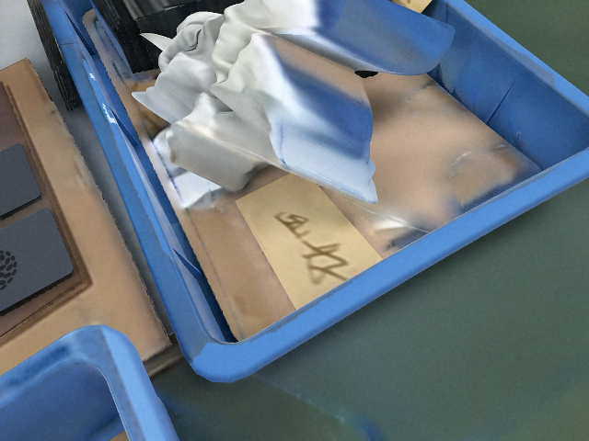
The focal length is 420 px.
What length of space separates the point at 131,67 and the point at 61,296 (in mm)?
181

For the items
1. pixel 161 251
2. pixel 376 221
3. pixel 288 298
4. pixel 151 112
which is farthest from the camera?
pixel 151 112

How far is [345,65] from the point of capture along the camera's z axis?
235 mm

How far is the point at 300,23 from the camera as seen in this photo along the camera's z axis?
0.226 m

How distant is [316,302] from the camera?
18.2 centimetres

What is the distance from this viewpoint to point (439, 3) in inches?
11.14

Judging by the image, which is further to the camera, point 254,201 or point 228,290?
point 254,201

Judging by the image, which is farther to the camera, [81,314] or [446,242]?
[81,314]

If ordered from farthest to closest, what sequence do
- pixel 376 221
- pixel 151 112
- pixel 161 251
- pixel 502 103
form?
pixel 151 112
pixel 502 103
pixel 376 221
pixel 161 251

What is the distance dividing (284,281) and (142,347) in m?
0.087

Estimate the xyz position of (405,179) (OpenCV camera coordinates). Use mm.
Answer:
(69, -26, 264)

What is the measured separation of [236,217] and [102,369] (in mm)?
122

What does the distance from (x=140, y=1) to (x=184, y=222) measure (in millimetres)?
171

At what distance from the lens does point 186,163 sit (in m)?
0.252

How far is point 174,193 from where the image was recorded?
274 mm

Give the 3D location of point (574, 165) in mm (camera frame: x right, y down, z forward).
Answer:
(139, -27, 210)

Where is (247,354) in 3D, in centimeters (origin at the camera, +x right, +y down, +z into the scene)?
(-2.0, 5.5, 17.4)

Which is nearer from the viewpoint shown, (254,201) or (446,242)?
(446,242)

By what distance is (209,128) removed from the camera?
0.221 meters

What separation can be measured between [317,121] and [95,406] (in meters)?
0.172

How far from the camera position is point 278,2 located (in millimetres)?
226

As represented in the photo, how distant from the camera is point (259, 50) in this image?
210 millimetres

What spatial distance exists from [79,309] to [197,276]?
71 mm
